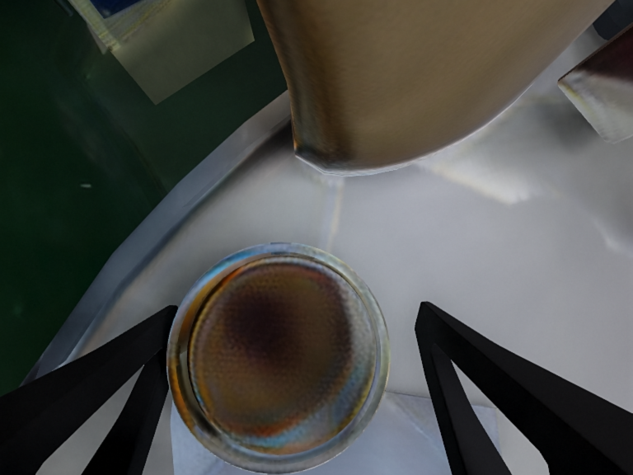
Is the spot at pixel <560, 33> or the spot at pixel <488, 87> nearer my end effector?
spot at pixel <488, 87>
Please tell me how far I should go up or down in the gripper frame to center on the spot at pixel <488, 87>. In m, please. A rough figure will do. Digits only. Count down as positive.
-0.08
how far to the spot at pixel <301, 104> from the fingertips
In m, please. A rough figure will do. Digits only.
0.07
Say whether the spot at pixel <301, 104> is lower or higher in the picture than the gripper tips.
higher
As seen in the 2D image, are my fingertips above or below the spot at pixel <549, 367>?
above
